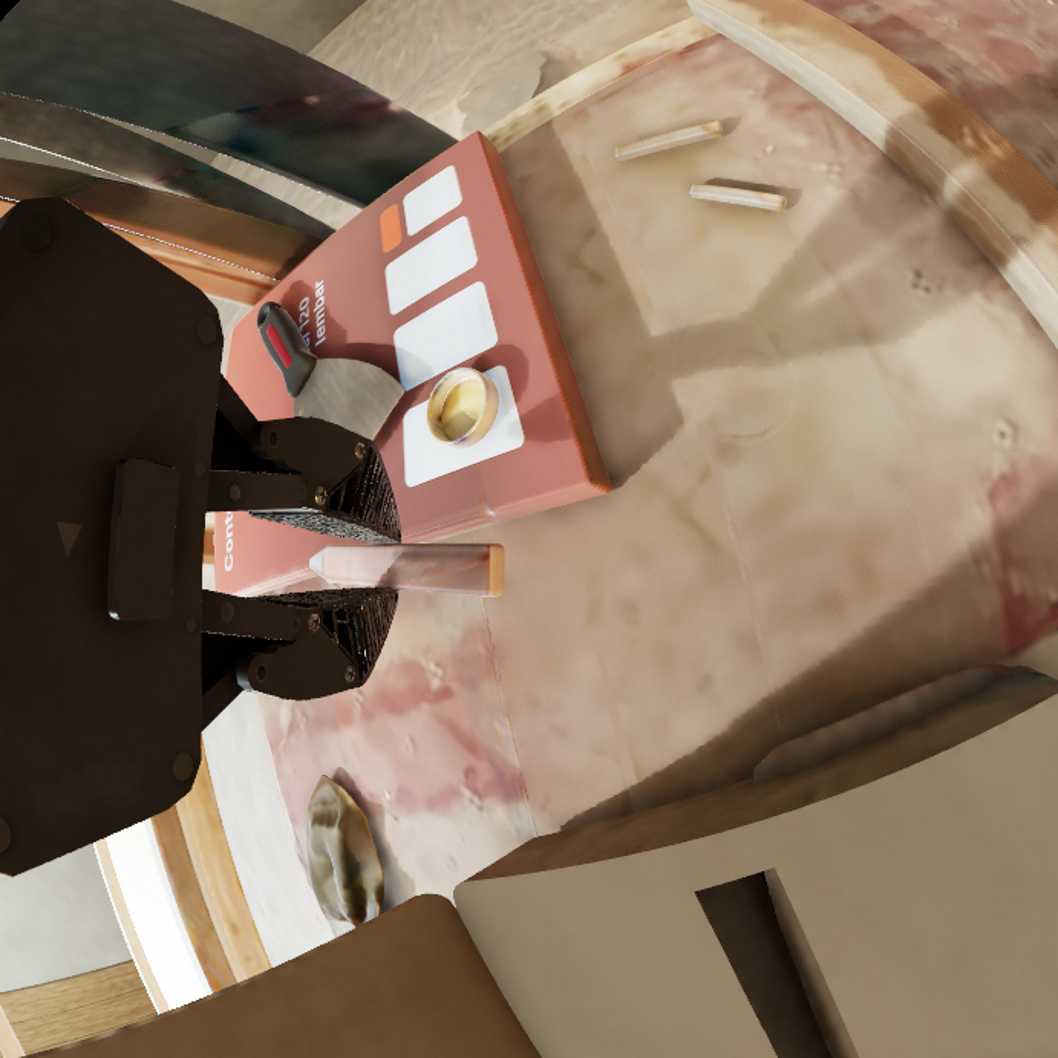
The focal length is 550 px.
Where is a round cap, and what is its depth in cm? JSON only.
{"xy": [457, 398], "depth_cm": 25.7}
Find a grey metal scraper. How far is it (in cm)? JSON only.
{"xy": [316, 392], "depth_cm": 30.8}
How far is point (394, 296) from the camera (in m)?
0.29
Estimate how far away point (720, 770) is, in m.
0.21
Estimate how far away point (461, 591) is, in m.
0.17
